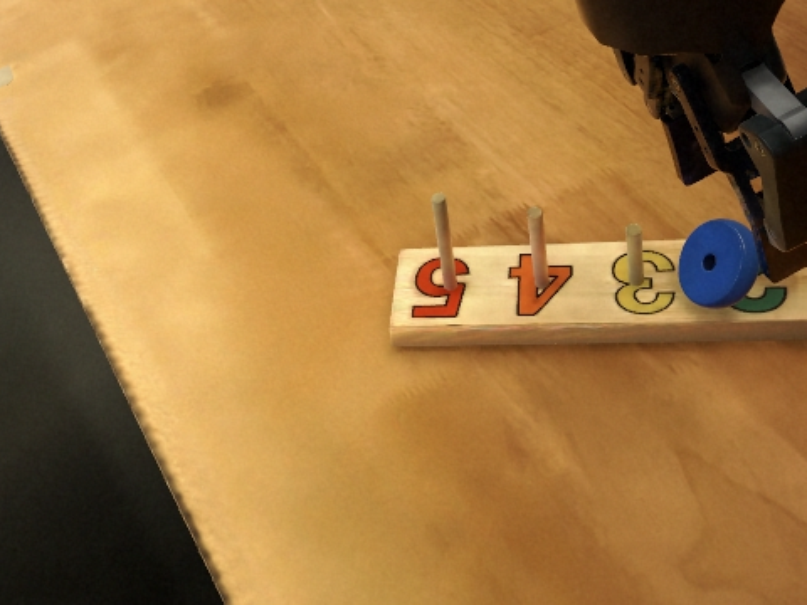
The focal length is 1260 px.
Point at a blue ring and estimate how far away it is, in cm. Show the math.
Location: (728, 252)
Opposite edges: (718, 218), (718, 308)
Size in the image = 308 - 218 = 90 px
Real size ≈ 3.8 cm
Depth = focal length × real size / size in the image = 1260 × 3.8 / 90 = 53.2 cm
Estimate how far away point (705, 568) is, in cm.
46.0
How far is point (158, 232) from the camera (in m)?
0.670
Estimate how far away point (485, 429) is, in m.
0.528
